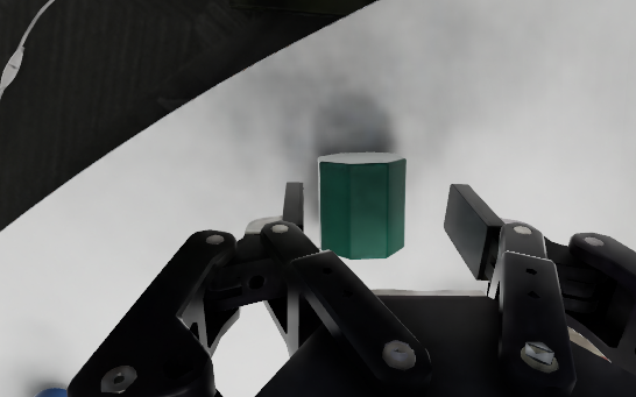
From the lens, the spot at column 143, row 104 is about 85.1cm away.
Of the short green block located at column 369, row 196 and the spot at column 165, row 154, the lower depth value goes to the short green block located at column 369, row 196.
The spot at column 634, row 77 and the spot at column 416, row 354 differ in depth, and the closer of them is the spot at column 416, row 354.
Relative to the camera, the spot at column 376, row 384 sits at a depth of 6.9cm.
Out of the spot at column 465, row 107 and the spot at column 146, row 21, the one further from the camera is the spot at column 146, row 21.
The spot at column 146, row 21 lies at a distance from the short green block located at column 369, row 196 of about 84.3cm.
